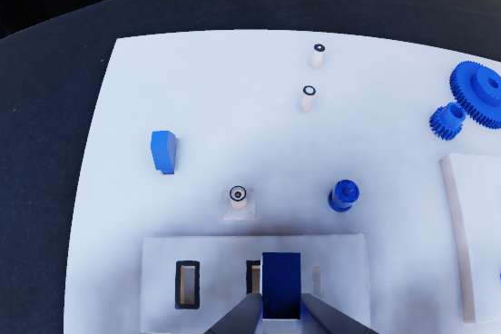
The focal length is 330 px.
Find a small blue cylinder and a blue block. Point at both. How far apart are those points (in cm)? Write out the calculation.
Small blue cylinder: pixel (346, 193), depth ~ 16.7 cm
Blue block: pixel (287, 292), depth ~ 9.7 cm
Difference across the image ~ 4.8 cm
Depth difference = 16.7 - 9.7 = 7.0 cm
Total distance = sqrt(difference across the image**2 + depth difference**2) = sqrt(4.8**2 + 7.0**2) = 8.5 cm
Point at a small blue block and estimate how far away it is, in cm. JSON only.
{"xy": [167, 166], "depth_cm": 17.1}
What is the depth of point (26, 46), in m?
0.23
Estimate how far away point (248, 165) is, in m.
0.19
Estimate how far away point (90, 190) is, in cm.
17.9
